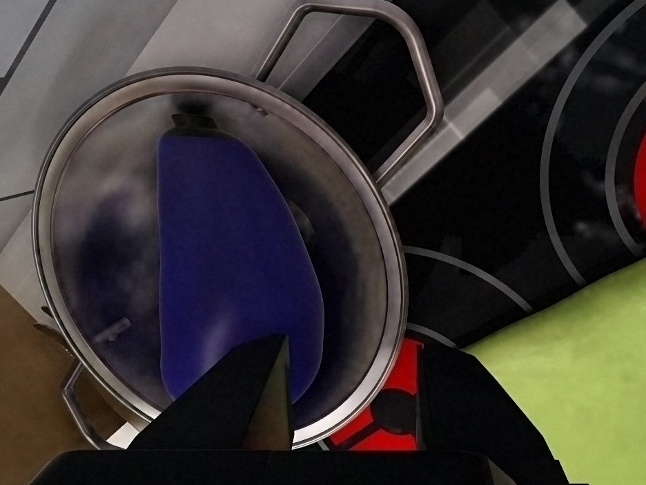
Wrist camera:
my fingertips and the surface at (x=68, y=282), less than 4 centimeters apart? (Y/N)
N
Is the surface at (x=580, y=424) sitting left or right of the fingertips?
right
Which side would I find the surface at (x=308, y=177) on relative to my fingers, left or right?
left
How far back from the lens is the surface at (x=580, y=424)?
12.9 centimeters
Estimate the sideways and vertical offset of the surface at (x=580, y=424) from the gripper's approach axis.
right: 5.5 centimeters and down: 2.9 centimeters
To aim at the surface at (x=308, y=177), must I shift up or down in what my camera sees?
up
